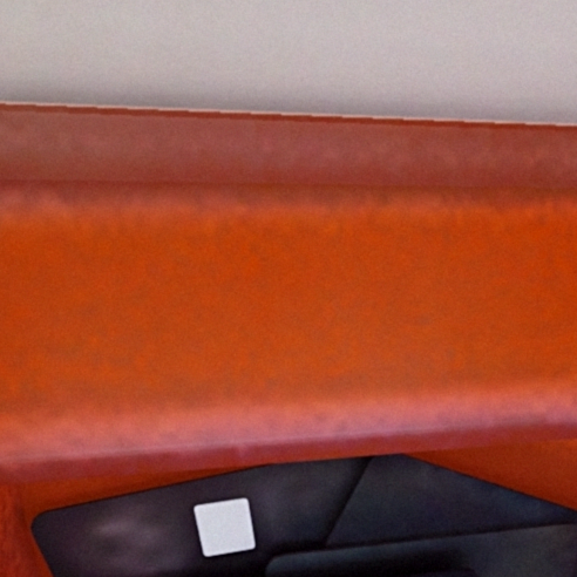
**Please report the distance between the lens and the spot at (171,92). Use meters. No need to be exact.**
0.08 meters

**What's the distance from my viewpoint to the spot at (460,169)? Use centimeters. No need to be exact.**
6 centimeters

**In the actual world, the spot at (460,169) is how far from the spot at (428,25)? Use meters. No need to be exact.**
0.03 meters

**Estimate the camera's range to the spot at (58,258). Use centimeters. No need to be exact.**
6 centimeters

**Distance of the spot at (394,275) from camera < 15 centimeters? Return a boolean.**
true

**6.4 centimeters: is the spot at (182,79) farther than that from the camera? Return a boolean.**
true

